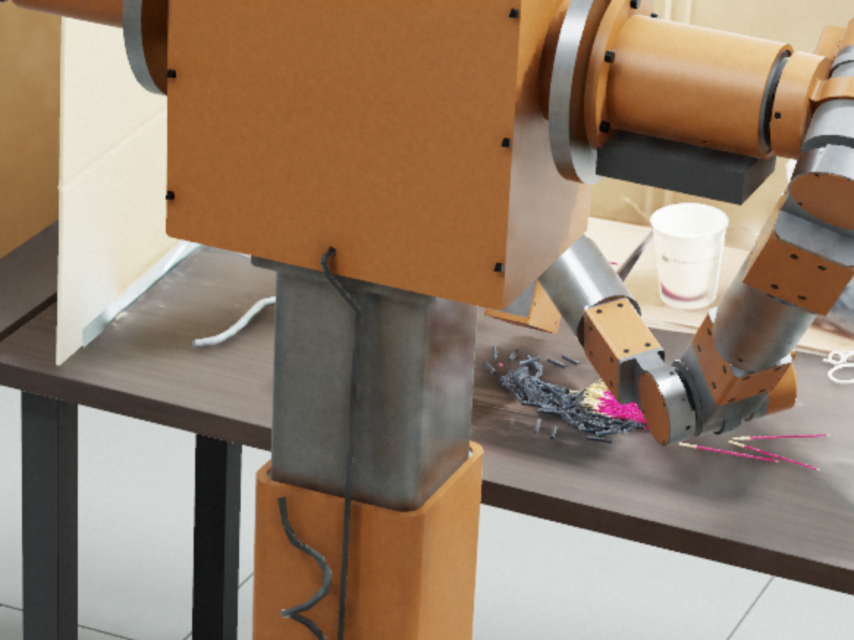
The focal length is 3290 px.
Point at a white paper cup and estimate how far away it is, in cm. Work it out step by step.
Location: (697, 237)
Edge pixels: (689, 202), (689, 307)
Size in the image = 307 - 202 = 105 px
Actual size ≈ 10.6 cm
Distance from the camera = focal length * actual size / size in the image = 3290 * 10.6 / 105 = 332.1 cm
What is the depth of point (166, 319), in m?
3.146
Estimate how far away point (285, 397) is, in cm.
247.2
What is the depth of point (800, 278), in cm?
232.0
